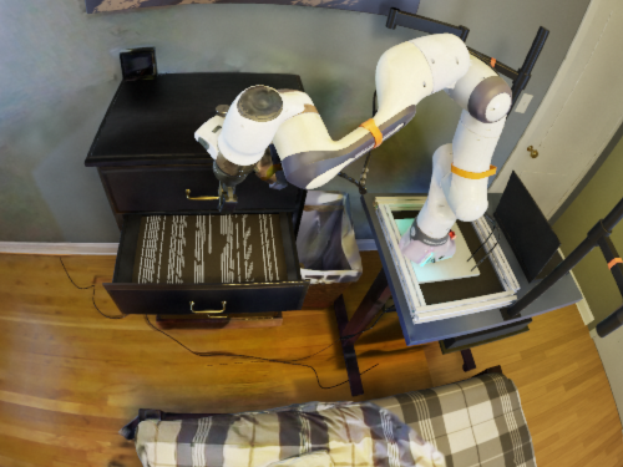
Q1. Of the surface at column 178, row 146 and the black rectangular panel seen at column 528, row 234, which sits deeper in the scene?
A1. The black rectangular panel seen at column 528, row 234.

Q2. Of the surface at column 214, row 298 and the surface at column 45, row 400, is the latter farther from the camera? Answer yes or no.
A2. Yes.

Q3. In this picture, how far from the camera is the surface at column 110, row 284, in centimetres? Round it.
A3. 86 centimeters.

